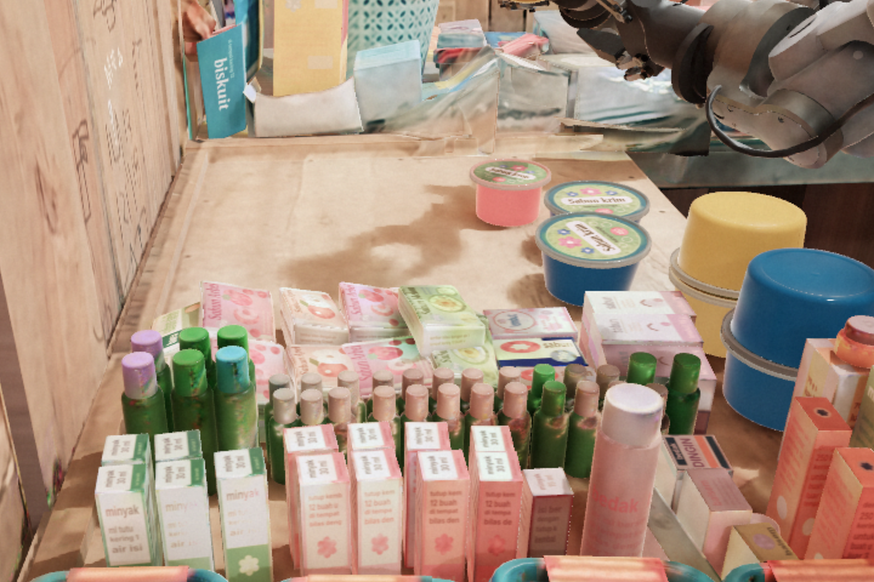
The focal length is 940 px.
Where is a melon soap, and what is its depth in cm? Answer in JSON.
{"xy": [436, 329], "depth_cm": 77.5}
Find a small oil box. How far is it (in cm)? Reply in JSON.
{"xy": [115, 500], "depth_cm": 56.8}
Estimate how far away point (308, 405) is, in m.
0.688
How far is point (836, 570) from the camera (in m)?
0.523
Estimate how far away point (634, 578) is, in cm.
51.9
